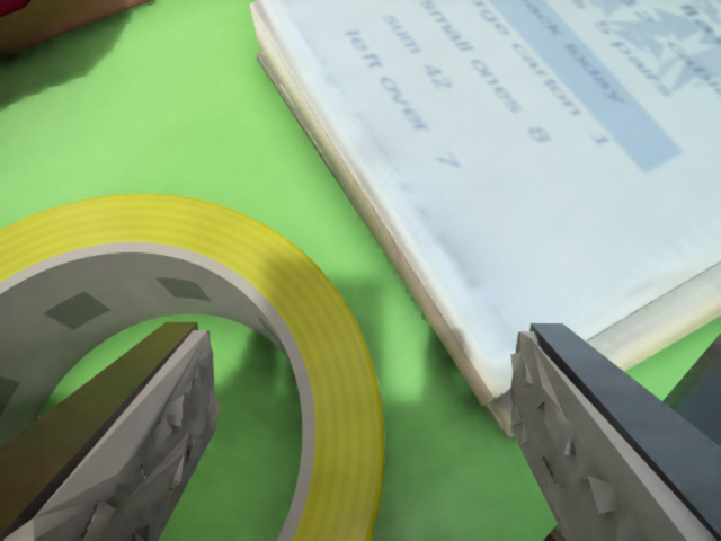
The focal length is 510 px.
Input: Can you see whether the spot at column 278, row 485 or the yellow tape roll at column 222, row 254 is farther from the camera?
Output: the spot at column 278, row 485
Input: Which is the more faraway one, the spot at column 334, row 452 or the spot at column 505, row 170?
Output: the spot at column 505, row 170
Input: how far is the spot at column 278, row 485 from the yellow tape roll at column 222, row 254 in real life
[inches]
Output: 2.5 inches
Input: Which is closer: the spot at column 370, row 255, the spot at column 2, row 409?
Output: the spot at column 2, row 409
Input: Checking: how far is the spot at column 65, row 320 from my camera right now? [inches]
Output: 5.0 inches
